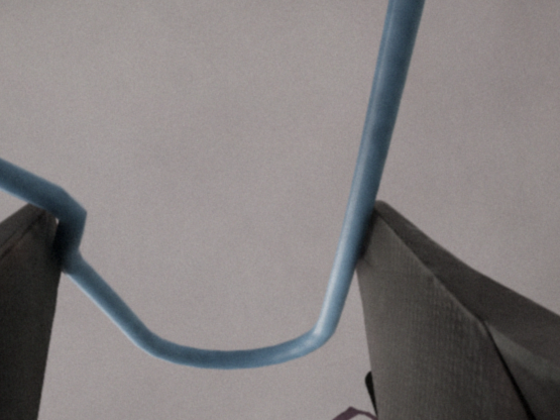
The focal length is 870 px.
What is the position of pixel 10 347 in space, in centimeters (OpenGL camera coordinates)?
(-3.7, -1.9, -12.0)

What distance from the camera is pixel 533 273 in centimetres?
85.8

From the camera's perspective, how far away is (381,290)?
13.7 cm

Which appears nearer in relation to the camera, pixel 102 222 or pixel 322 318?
pixel 322 318

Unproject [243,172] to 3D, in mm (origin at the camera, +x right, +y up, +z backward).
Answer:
(-36, 38, -874)

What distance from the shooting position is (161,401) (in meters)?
0.88

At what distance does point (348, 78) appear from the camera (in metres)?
0.87

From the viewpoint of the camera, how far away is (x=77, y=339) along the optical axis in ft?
2.89

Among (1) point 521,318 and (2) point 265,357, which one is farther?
(2) point 265,357

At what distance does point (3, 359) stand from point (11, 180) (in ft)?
0.09

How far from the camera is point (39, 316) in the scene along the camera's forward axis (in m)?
0.14

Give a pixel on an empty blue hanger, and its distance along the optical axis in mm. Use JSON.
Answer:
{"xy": [4, 176], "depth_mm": 125}

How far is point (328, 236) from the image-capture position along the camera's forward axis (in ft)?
2.85

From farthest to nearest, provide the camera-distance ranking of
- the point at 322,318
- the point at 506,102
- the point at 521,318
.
the point at 506,102 → the point at 322,318 → the point at 521,318

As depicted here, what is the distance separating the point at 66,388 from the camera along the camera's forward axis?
2.893 ft

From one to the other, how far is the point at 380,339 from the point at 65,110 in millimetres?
792

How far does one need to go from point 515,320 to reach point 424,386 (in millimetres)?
24

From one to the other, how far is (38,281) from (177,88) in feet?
2.48
